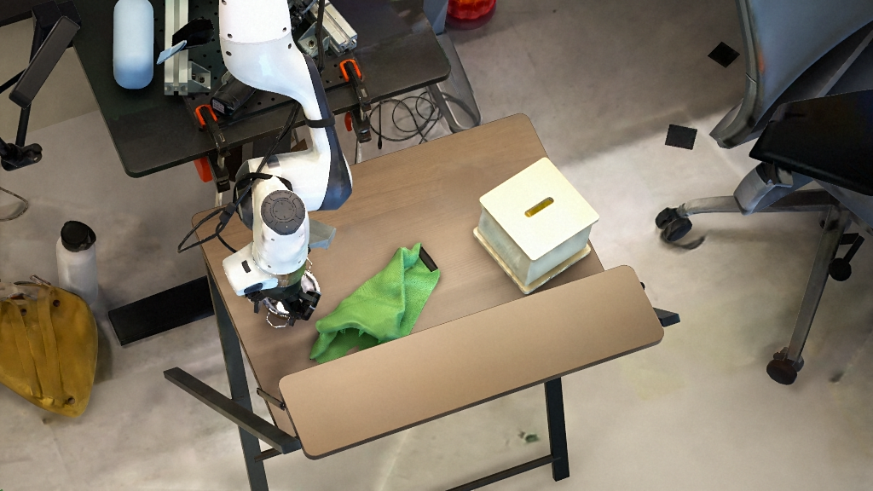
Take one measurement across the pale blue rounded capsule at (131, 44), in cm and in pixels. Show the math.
Actual span ≈ 6.7 cm
Endpoints: (113, 44), (153, 44)
Apparent span = 153 - 113 = 40 px
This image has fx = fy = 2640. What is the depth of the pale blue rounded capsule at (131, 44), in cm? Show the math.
Distance from the camera = focal length × actual span / apparent span = 2640 × 6.7 / 40 = 442.2 cm
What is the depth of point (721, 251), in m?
5.35
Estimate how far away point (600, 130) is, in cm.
546.6
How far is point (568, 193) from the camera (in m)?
4.45
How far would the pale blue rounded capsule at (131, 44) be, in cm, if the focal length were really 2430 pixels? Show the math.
Distance from the camera = focal length × actual span / apparent span = 2430 × 6.7 / 40 = 407.0 cm
